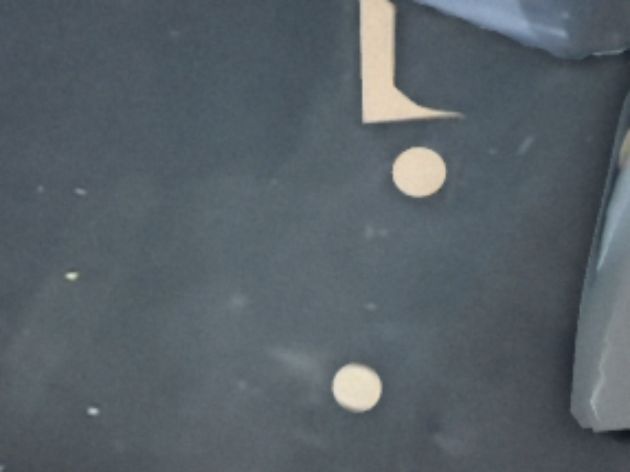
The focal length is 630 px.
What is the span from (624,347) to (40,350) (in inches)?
7.13

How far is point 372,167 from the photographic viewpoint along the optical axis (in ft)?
0.708

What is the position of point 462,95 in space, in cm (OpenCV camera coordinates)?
(5.1, -4.8, 22.0)

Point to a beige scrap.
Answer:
(378, 14)

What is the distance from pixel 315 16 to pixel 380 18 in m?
0.025

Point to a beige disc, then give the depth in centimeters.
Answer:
[426, 170], 21.1 centimeters

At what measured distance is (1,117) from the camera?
24.1cm

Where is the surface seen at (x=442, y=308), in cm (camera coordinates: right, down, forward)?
(4.0, 2.3, 19.9)

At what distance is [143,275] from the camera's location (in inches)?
8.43

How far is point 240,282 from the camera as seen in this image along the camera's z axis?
209 mm

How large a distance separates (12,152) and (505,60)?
0.599 ft

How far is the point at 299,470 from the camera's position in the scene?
0.189m

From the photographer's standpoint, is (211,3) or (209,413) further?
(211,3)

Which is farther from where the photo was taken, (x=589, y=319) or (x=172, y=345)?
(x=172, y=345)

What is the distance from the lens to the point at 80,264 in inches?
8.59

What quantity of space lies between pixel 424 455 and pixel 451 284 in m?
0.053

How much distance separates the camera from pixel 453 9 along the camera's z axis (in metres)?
0.228

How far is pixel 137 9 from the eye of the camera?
0.248m

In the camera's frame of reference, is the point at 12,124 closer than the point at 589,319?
No
